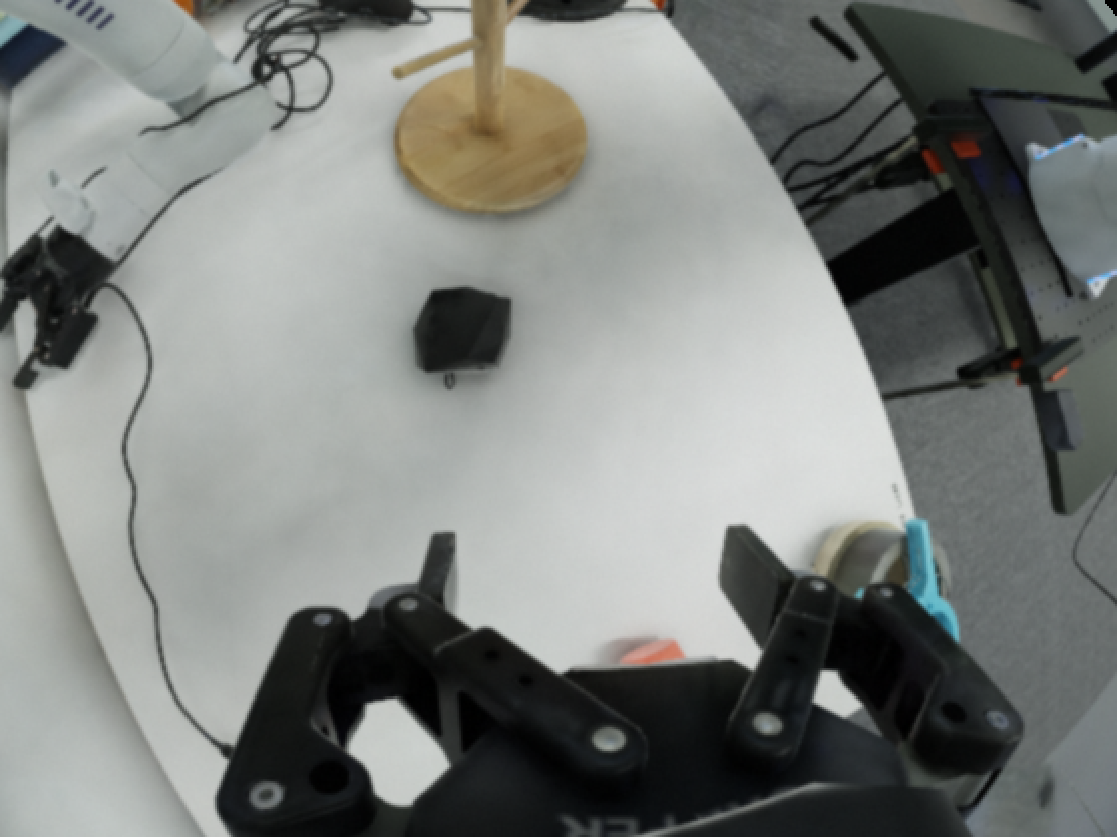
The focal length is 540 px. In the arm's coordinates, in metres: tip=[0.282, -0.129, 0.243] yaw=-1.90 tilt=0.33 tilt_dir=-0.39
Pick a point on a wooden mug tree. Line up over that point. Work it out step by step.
Wooden mug tree: pixel (492, 165)
Where the gripper would land: (532, 507)
Gap right in the picture ≈ -0.025 m
Gap up in the picture ≈ 0.279 m
Picture right, in the arm's axes = (cos(yaw), sin(yaw)) = (cos(-1.90), sin(-1.90)) = (-0.323, -0.946)
Picture up, in the arm's axes = (-sin(yaw), cos(yaw)) = (0.946, -0.323)
Move = gap right × picture right + gap up × picture up = -0.025 × (-0.323, -0.946) + 0.279 × (0.946, -0.323) = (0.272, -0.066) m
Goal = tip + move = (0.282, -0.129) + (0.272, -0.066) = (0.554, -0.195) m
Length of the move = √(0.272² + (-0.066)²) = 0.280 m
Already lined up (within 0.02 m)? 0.280 ≥ 0.02, so no
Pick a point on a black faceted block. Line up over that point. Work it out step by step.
Black faceted block: pixel (478, 324)
Where the gripper would land: (532, 507)
Gap right in the picture ≈ -0.037 m
Gap up in the picture ≈ 0.127 m
Picture right, in the arm's axes = (cos(yaw), sin(yaw)) = (cos(-1.90), sin(-1.90)) = (-0.323, -0.946)
Picture up, in the arm's axes = (-sin(yaw), cos(yaw)) = (0.946, -0.323)
Move = gap right × picture right + gap up × picture up = -0.037 × (-0.323, -0.946) + 0.127 × (0.946, -0.323) = (0.132, -0.006) m
Goal = tip + move = (0.282, -0.129) + (0.132, -0.006) = (0.414, -0.135) m
Length of the move = √(0.132² + (-0.006)²) = 0.132 m
Already lined up (within 0.02 m)? 0.132 ≥ 0.02, so no
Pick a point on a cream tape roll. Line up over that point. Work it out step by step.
Cream tape roll: pixel (839, 542)
Where the gripper would land: (532, 507)
Gap right in the picture ≈ 0.259 m
Gap up in the picture ≈ -0.034 m
Picture right, in the arm's axes = (cos(yaw), sin(yaw)) = (cos(-1.90), sin(-1.90)) = (-0.323, -0.946)
Picture up, in the arm's axes = (-sin(yaw), cos(yaw)) = (0.946, -0.323)
Move = gap right × picture right + gap up × picture up = 0.259 × (-0.323, -0.946) + (-0.034) × (0.946, -0.323) = (-0.116, -0.234) m
Goal = tip + move = (0.282, -0.129) + (-0.116, -0.234) = (0.166, -0.363) m
Length of the move = √((-0.116)² + (-0.234)²) = 0.261 m
Already lined up (within 0.02 m)? 0.261 ≥ 0.02, so no
